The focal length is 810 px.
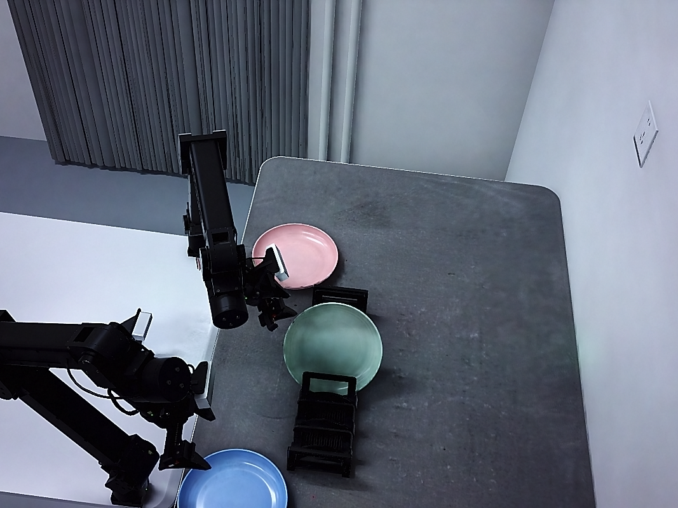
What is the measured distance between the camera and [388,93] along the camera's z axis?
2746 millimetres

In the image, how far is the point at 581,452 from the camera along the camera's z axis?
5.167 ft

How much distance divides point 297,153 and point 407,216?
3.513 feet

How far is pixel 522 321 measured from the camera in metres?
1.787

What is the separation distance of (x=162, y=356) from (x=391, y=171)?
0.781 m

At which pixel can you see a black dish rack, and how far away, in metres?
(319, 413), 1.600 metres

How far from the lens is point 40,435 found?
153.3 centimetres

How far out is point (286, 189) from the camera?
2028 millimetres

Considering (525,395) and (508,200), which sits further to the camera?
(508,200)

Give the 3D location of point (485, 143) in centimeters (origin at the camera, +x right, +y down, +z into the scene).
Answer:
(51.9, -39.1, 286.3)

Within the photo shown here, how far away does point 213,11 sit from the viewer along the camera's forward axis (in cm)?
257.5

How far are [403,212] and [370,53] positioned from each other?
848 millimetres

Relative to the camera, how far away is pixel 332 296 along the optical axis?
5.664 ft

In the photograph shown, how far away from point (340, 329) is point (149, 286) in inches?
18.45

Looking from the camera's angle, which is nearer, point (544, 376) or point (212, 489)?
point (212, 489)

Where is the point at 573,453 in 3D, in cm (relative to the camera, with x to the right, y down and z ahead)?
(45.8, 39.0, 157.2)

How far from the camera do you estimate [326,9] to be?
2.501 metres

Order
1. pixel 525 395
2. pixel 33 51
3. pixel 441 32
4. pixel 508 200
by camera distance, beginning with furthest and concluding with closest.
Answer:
pixel 33 51 > pixel 441 32 > pixel 508 200 > pixel 525 395
